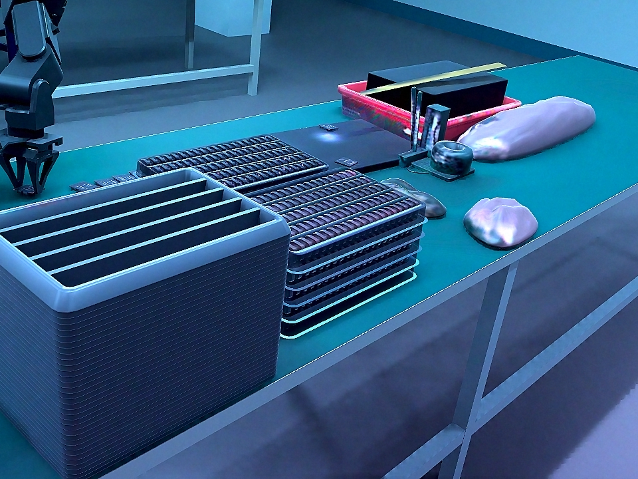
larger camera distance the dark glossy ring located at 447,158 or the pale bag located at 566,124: The pale bag.
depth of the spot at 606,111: 7.6 ft.
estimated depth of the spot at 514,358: 7.7 ft.
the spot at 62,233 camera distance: 2.5 ft.
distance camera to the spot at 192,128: 5.6 ft.
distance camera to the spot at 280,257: 2.8 ft.
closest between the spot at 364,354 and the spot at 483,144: The spot at 483,144.
